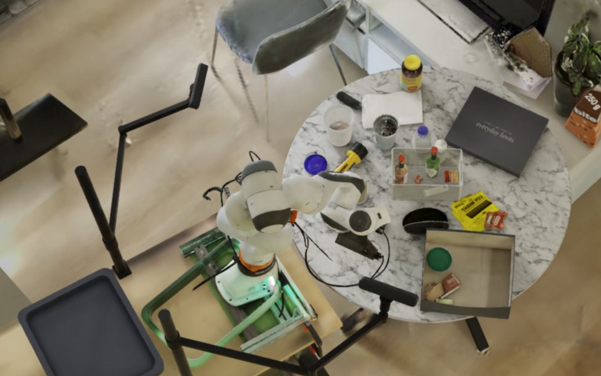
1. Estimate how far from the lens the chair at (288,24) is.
The camera is 5.13 m from the chair at (288,24).
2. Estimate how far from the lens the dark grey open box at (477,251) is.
The camera is 4.30 m from the dark grey open box at (477,251).
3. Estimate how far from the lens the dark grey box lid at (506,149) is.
The camera is 4.45 m from the dark grey box lid at (506,149).
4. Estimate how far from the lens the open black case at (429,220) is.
The camera is 4.36 m from the open black case at (429,220).
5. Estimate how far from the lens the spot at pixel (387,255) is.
The camera is 4.31 m from the spot at pixel (387,255).
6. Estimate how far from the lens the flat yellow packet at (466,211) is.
The camera is 4.38 m from the flat yellow packet at (466,211).
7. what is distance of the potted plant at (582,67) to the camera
Somewhere near 4.34 m.
